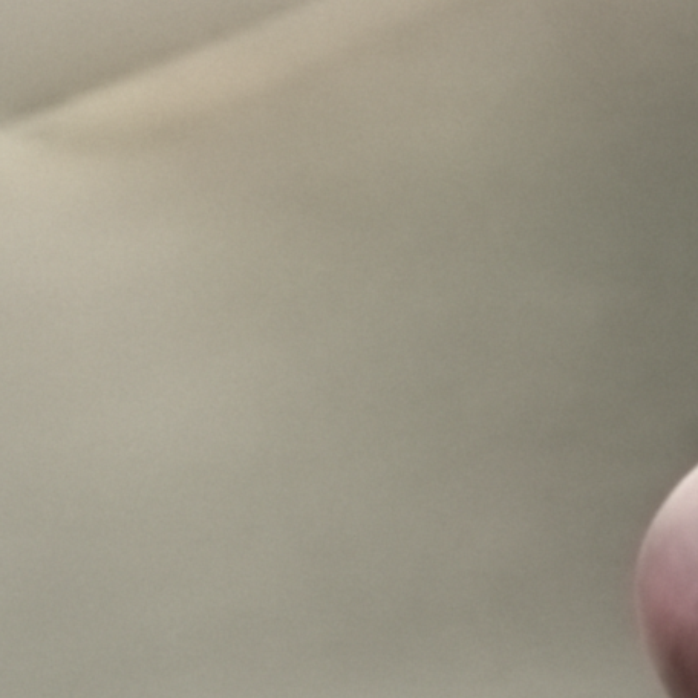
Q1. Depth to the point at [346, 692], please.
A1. ~30.9 cm.

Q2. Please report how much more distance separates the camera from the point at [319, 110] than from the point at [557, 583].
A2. ~10.8 cm.

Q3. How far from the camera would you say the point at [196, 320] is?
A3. ~38.0 cm.

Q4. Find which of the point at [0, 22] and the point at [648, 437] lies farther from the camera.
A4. The point at [0, 22].

